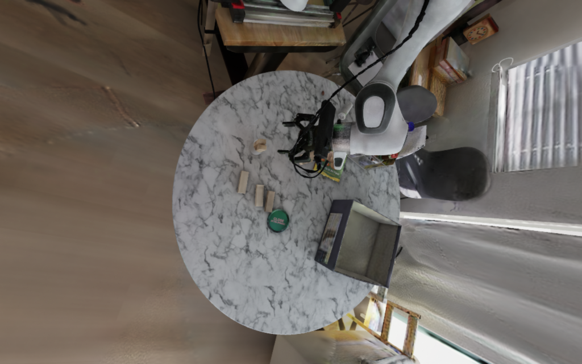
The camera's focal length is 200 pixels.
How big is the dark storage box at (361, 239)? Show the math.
Actual size ≈ 27.9 cm
Endpoints: (350, 277), (371, 209)
Size in pixels = sqrt((371 - 350)^2 + (277 - 209)^2) = 71 px
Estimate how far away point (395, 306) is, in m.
1.450
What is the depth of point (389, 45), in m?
1.568
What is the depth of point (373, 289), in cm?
157.1
